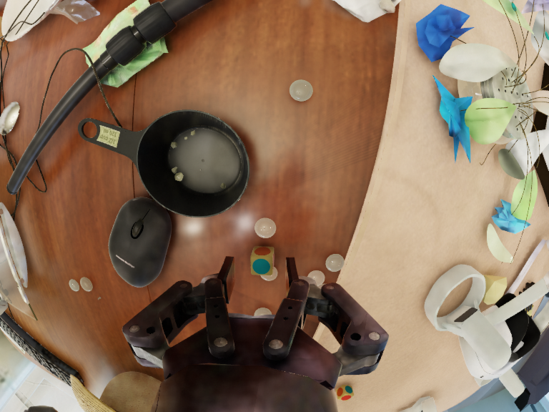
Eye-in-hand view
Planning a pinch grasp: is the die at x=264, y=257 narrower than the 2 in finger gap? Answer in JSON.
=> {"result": true}
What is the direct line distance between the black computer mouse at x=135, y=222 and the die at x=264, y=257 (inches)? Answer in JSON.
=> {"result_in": 4.9}
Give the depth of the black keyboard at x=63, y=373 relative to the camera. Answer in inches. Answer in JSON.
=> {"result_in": 11.7}
